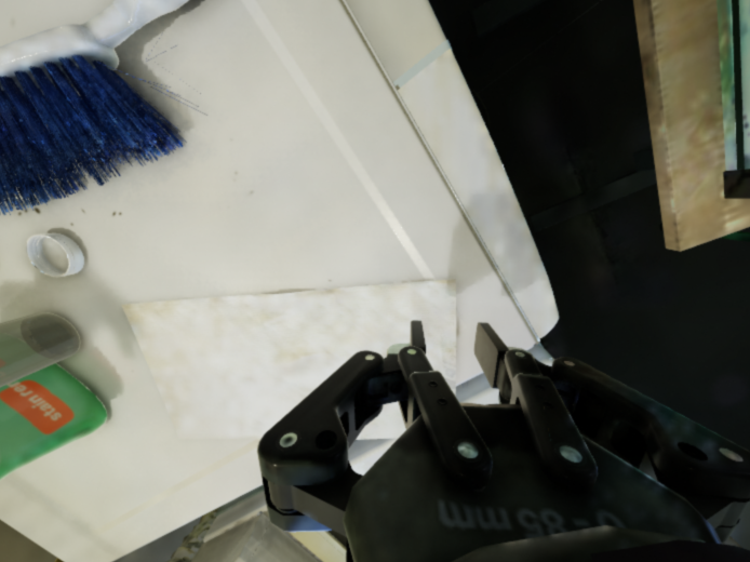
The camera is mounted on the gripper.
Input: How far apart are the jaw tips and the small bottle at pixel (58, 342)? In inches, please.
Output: Roughly 12.5 in.
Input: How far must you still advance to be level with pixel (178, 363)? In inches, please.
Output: Something like 2.3 in.
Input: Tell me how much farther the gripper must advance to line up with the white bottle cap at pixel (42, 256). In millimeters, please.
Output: Roughly 59 mm ahead of the tips.
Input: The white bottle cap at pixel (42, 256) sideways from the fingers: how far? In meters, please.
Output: I'd say 0.316 m to the left.
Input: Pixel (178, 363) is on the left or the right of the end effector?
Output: It's left for pixel (178, 363).
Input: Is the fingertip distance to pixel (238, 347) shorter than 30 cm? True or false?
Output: True.
